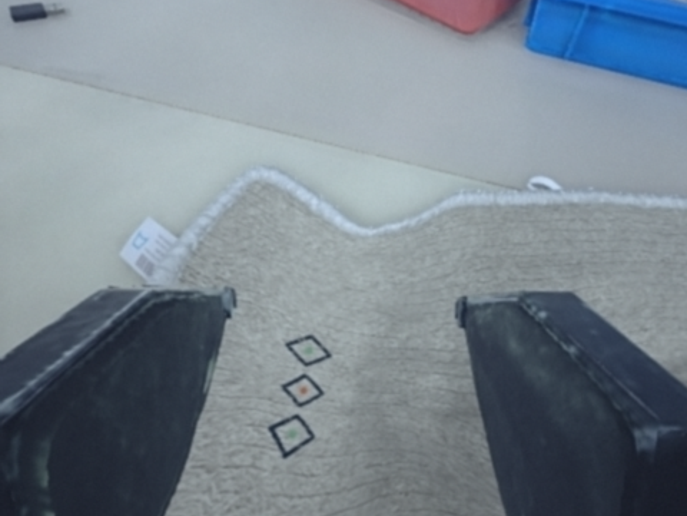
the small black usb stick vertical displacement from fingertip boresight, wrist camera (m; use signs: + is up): 0.11
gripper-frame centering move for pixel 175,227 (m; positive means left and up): (0.09, -0.02)
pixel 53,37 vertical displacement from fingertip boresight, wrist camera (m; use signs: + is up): 0.08
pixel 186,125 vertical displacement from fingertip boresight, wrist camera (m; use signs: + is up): 0.02
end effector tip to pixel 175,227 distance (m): 0.16
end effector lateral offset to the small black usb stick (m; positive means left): 0.25
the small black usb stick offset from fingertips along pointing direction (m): 0.29
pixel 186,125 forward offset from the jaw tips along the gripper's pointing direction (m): 0.20
